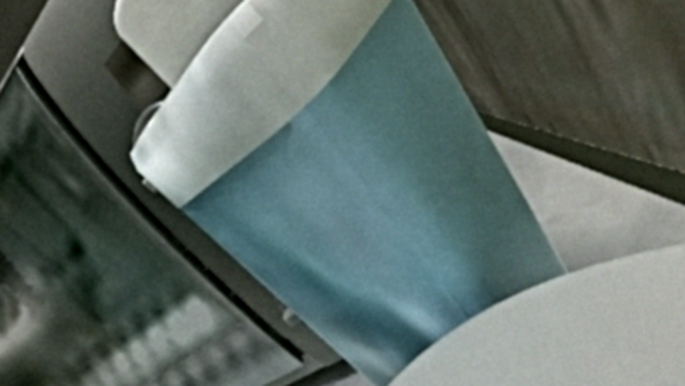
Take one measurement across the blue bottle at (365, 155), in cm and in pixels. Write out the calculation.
Physical size ~ 6.6 cm
Edge pixels: (223, 247), (464, 93)
Size in pixels = sqrt((464 - 223)**2 + (247 - 93)**2) = 286 px
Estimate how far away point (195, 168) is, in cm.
7.3
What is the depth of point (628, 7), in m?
0.12
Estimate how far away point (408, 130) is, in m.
0.07
